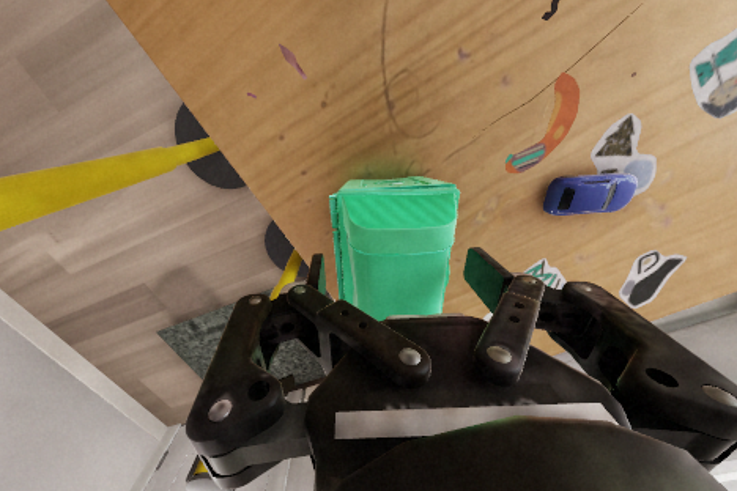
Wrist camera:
### left or right of the gripper, the blue car at (622, 186)?
right

### Across and up/down, how far is point (348, 263) from where the TCP is pointing? [cm]
left: 2.9 centimeters, down: 1.2 centimeters

### For the tool to point directly at the blue car at (622, 186), does it move up or down in the camera picture?
up

### Still short of the blue car at (622, 186) after the jaws advance 4 centimeters straight ahead? (Y/N)
Y

### If the end effector travels 10 centimeters straight along where it's pointed, does it stop short of point (698, 33)? (Y/N)
N

### left/right + up/down from the gripper's centerline to point (698, 33)
[cm]
right: 21.2 centimeters, up: 12.8 centimeters

### How far ahead, along the approach direction, is point (348, 263) from the gripper fingers? [cm]
0.7 centimeters

